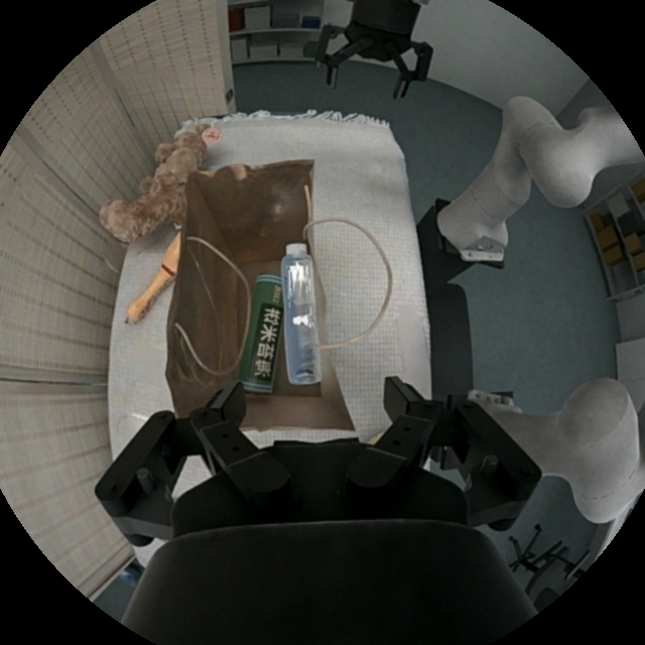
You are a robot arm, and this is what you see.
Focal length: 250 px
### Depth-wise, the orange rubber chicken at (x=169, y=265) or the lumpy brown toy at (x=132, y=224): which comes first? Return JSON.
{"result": "lumpy brown toy"}

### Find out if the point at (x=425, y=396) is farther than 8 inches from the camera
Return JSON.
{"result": true}

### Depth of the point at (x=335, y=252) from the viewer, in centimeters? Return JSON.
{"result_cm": 51.7}

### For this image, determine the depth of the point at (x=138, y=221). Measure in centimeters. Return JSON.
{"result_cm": 36.6}

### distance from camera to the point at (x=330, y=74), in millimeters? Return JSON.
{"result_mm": 215}

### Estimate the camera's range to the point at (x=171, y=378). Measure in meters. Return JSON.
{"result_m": 0.186}

